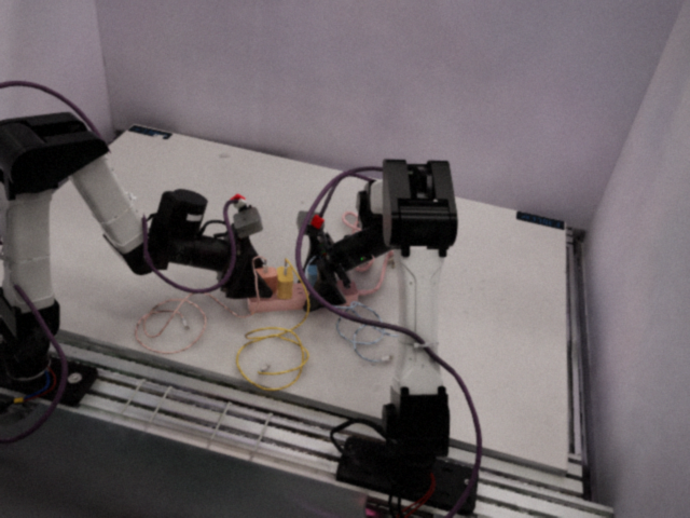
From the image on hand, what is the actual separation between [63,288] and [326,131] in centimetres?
71.4

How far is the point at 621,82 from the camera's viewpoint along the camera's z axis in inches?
53.99

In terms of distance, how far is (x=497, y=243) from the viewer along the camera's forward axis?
4.750 feet

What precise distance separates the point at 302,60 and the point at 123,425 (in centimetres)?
90.9

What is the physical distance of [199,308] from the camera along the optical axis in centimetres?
117.5

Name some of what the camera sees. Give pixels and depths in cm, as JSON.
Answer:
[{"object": "yellow plug", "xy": [281, 294], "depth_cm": 118.9}]

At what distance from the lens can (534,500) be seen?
0.958m

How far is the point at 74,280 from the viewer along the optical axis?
122.4cm

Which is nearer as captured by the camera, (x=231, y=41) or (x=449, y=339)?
(x=449, y=339)

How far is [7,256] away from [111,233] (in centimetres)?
14.3

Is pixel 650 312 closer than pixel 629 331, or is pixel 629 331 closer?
pixel 650 312

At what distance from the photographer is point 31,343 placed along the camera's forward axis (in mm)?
962

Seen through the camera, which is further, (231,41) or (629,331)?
(231,41)

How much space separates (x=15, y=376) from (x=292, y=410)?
16.73 inches

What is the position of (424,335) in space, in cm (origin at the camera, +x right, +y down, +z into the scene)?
(10.6, 10.1, 88.0)

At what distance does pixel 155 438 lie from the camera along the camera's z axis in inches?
38.39

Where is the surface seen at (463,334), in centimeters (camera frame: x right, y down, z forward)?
(21.7, 13.8, 121.3)

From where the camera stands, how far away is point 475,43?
1.396 m
